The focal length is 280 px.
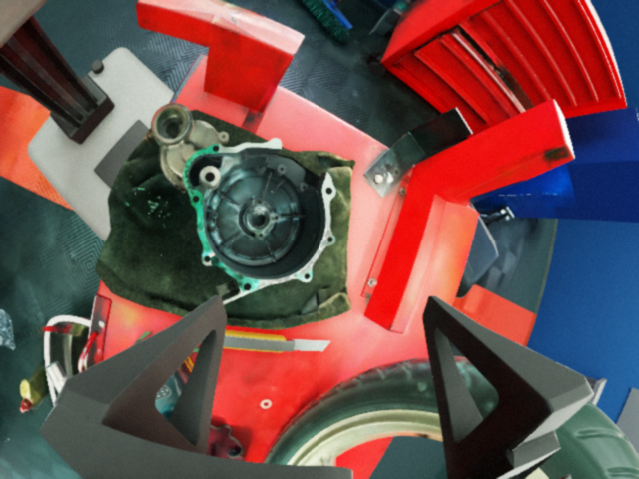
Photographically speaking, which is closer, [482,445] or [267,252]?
[482,445]

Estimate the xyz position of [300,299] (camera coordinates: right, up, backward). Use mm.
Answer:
(-28, -85, -395)

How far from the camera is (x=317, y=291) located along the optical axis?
40.5 cm

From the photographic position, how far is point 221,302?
115mm

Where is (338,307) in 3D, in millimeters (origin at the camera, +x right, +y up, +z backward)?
(29, -101, -411)

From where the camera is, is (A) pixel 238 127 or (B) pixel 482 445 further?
(A) pixel 238 127

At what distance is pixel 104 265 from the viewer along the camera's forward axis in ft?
0.95

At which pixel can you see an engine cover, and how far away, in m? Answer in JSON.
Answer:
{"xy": [282, 216], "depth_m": 0.362}

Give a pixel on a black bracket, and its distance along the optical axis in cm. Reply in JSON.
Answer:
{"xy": [416, 139], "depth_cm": 45.8}

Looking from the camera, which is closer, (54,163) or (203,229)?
(203,229)

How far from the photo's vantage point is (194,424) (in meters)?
0.08

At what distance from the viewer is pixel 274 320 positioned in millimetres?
377

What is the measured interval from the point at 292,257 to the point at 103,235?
66.0 cm

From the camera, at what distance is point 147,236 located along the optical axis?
308 millimetres

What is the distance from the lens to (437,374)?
99mm

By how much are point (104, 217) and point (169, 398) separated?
640 mm

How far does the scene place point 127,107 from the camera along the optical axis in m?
0.64

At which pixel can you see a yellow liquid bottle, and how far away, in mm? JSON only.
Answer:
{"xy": [37, 384], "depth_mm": 586}

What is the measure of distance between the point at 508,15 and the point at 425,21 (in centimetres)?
33.8

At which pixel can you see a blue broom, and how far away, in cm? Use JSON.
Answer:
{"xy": [333, 10], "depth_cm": 95.3}

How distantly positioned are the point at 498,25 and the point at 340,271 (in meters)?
0.97
